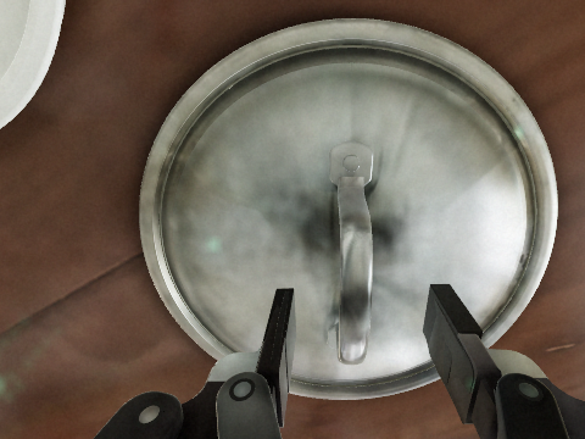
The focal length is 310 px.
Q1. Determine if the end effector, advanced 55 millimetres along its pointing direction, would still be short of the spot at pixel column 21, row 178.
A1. No

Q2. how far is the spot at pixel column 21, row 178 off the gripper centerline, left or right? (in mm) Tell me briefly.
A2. That's 152 millimetres to the left.

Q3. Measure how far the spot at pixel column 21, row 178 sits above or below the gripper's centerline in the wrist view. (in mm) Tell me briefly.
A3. Approximately 42 millimetres up.

